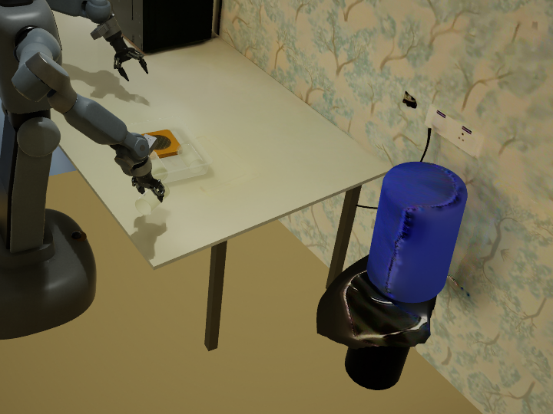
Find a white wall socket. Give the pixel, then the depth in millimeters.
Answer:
(438, 126), 2594 millimeters

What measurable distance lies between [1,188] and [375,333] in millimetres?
1463

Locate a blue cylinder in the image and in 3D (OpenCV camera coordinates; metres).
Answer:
(401, 254), at (0.399, 0.154, 2.382)

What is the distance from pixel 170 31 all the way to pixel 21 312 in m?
1.407

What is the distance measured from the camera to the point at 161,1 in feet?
10.607

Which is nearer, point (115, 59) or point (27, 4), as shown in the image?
point (27, 4)

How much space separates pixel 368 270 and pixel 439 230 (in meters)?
0.357

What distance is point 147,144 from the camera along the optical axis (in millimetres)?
2164

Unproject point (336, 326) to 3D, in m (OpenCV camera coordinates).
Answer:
(0.212, 0.419, 2.612)

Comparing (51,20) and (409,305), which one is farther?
(409,305)

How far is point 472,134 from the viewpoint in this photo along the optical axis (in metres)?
2.483

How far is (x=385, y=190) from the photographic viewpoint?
7.668 feet

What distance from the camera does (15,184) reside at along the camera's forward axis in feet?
8.595

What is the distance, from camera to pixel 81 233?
3036 millimetres

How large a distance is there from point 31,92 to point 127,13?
1.540m

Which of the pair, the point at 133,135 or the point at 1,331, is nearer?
the point at 133,135

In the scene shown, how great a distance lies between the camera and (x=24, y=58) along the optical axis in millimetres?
1997

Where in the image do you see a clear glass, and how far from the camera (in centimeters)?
(148, 202), 237.9 centimeters

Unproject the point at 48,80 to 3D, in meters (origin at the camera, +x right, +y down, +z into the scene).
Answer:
(-0.584, -0.326, 1.903)

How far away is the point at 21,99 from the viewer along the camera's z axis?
2443 millimetres
